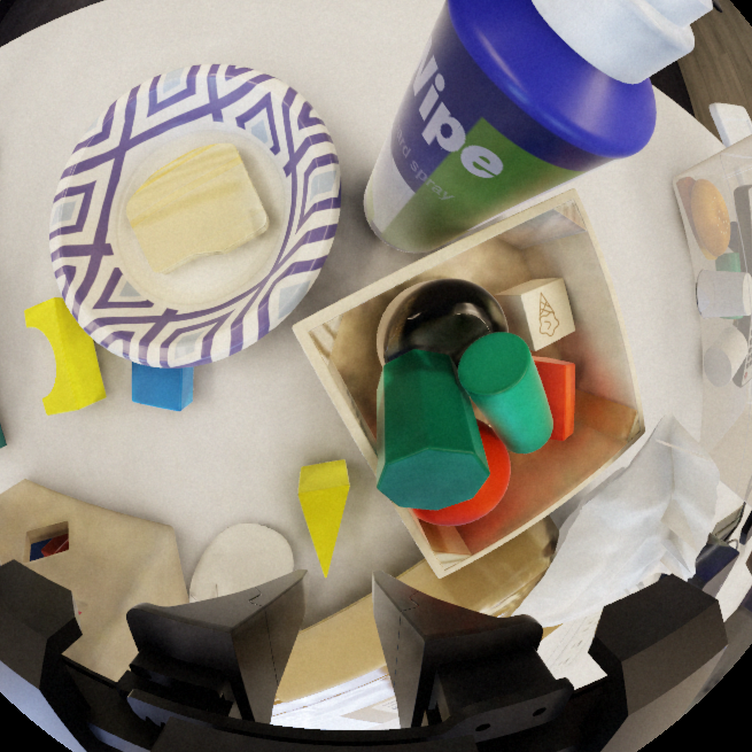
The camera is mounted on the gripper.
To pick up the green block at pixel <427, 396>, how wide is it across? Measure in millimetres. Answer: 39
What is the depth value of the yellow arch block at pixel <83, 364>? Measure in millimetres. Answer: 148
Estimate how far the blue spray bottle at pixel <483, 152> lies from the green block at pixel <427, 396> in the physical scene. Measure in millimetres. Answer: 83
